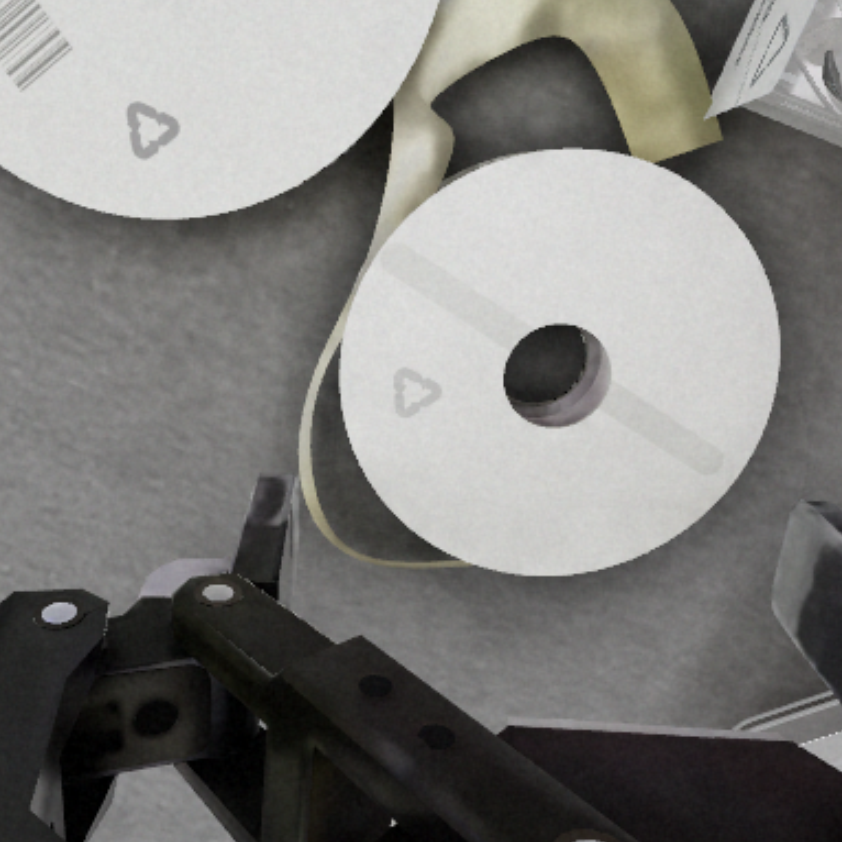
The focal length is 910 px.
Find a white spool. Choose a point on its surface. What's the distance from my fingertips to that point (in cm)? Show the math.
Where the fingertips would meet: pixel (527, 505), depth ≈ 17.1 cm
White spool: pixel (629, 229), depth ≈ 16.3 cm
Ahead = object depth − fingertip depth = 16.3 − 17.1 = -0.8 cm
Right of the fingertips ≈ 1.7 cm
Down from the fingertips ≈ -5.0 cm
Distance = √(ahead² + right² + down²) = √((-0.8)² + 1.7² + (-5.0)²) = 5.3 cm
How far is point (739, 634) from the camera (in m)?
0.207
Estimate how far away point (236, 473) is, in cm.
19.9
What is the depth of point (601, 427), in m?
0.174
